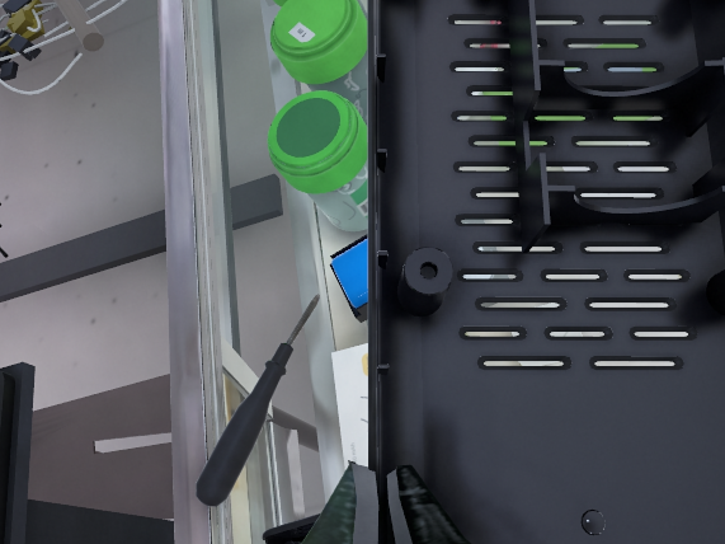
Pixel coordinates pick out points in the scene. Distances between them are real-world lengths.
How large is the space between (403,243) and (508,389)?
3.6 cm

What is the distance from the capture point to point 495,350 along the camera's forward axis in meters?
0.148

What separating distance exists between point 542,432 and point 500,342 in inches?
0.75

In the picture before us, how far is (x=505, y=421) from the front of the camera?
0.144 metres

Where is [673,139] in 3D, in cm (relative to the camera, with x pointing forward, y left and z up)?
(15.9, -6.7, 2.9)

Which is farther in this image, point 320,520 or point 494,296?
point 494,296

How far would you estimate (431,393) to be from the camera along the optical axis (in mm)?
145

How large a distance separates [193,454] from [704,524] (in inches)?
14.19

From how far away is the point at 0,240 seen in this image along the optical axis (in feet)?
5.429

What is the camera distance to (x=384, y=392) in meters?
0.141

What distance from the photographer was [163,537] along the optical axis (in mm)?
636

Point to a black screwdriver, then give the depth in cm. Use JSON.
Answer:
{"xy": [232, 450], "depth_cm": 42.4}

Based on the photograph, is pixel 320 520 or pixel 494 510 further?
pixel 494 510

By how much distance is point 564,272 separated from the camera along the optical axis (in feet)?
0.500

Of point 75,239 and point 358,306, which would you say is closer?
point 358,306

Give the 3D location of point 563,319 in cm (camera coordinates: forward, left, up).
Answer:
(14.9, -4.0, -1.0)

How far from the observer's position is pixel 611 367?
0.147 m

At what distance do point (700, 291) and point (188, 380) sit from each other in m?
0.375
